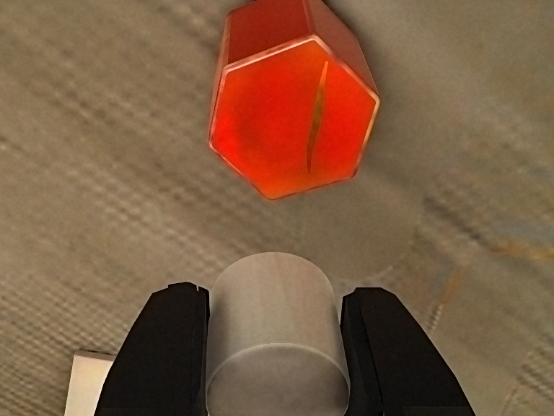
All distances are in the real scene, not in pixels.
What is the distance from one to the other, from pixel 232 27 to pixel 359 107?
4.0 cm

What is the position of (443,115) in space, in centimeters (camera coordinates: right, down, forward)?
(5.0, -2.7, 19.8)

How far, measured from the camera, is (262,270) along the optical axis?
14.1 centimetres

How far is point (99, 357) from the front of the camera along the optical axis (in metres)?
0.247

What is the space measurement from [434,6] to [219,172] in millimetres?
79

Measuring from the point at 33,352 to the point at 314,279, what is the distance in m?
0.151

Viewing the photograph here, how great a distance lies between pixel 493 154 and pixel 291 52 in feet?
0.303

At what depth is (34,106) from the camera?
0.191 m

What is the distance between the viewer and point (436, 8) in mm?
180

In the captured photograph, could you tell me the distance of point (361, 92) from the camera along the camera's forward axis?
0.147 m

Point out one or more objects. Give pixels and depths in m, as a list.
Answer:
- red hexagonal block (282, 86): 0.146 m

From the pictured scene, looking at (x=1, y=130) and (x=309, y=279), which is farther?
(x=1, y=130)

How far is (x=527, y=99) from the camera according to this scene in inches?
7.72

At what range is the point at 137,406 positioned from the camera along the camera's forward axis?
0.108 meters

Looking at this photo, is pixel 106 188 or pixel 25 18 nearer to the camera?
pixel 25 18

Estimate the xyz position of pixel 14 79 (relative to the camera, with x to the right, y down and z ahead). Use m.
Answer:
(-0.076, -0.037, 0.187)

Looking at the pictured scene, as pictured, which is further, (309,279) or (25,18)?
(25,18)

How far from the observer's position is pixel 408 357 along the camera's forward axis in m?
0.121
